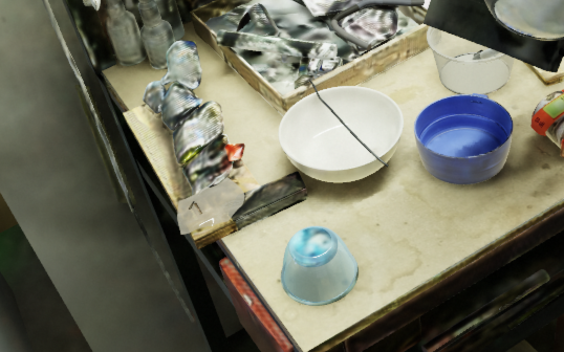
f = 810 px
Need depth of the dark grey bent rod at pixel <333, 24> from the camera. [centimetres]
106.5 cm

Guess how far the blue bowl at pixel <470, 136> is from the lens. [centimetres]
94.6 cm

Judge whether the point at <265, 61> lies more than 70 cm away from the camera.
yes

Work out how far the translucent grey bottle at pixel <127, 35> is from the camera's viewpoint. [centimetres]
113.7 cm

